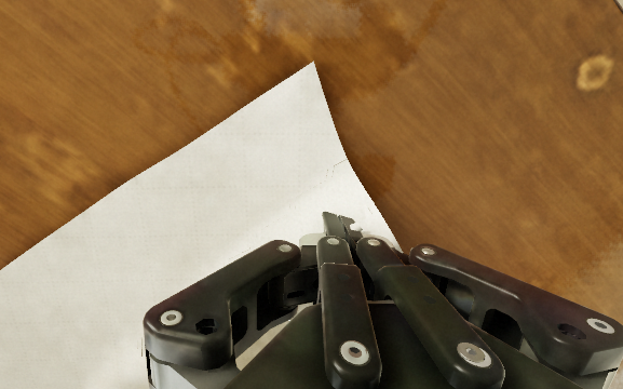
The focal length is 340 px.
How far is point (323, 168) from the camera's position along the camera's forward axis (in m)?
0.164

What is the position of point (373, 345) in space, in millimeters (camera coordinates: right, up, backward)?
(13, -33, -77)

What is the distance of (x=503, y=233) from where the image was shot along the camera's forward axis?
0.194m

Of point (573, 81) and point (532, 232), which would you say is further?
point (532, 232)

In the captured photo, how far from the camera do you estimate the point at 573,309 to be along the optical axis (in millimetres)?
103

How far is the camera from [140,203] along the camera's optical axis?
16.1 centimetres

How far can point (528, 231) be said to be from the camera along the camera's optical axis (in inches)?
7.68

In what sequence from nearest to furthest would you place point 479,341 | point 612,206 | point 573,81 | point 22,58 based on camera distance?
point 479,341, point 22,58, point 573,81, point 612,206

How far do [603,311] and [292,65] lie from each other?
0.756 ft

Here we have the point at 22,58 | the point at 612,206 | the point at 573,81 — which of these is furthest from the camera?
the point at 612,206

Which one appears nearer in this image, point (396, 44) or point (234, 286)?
point (234, 286)

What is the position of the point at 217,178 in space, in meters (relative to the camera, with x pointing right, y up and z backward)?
(-0.046, 0.008, -0.162)

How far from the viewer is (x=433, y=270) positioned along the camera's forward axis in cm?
12.2

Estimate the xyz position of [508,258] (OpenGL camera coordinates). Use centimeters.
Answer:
(10.7, -3.5, -20.0)

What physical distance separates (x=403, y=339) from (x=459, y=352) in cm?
1.4

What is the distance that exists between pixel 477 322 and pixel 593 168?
12.4cm

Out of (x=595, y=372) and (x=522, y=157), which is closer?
(x=595, y=372)

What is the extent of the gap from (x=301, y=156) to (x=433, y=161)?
0.066m

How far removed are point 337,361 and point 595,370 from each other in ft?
0.225

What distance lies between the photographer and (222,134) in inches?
6.08

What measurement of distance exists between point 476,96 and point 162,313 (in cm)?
15.9

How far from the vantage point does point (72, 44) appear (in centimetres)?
13.7

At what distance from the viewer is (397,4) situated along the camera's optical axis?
14.8 centimetres
